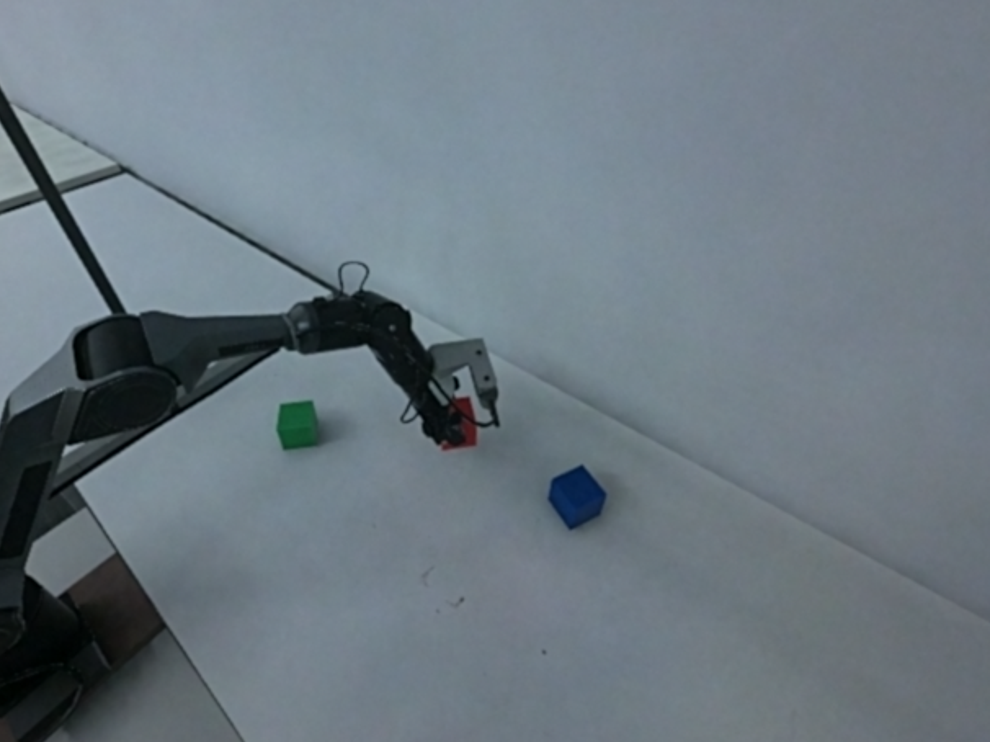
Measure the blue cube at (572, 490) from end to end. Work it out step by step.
Actual size: about 7.0 cm
Edges: (562, 474), (592, 519)
Size in pixels = sqrt((592 - 562)^2 + (519 - 474)^2) = 54 px
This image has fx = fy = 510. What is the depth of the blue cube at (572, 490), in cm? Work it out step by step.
Depth = focal length * actual size / size in pixels = 510 * 7.0 / 54 = 66.1 cm
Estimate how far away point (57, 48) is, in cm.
165.2
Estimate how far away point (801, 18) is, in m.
0.42
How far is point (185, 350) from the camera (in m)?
0.44
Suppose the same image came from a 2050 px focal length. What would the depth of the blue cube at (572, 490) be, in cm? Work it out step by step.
Depth = focal length * actual size / size in pixels = 2050 * 7.0 / 54 = 265.7 cm
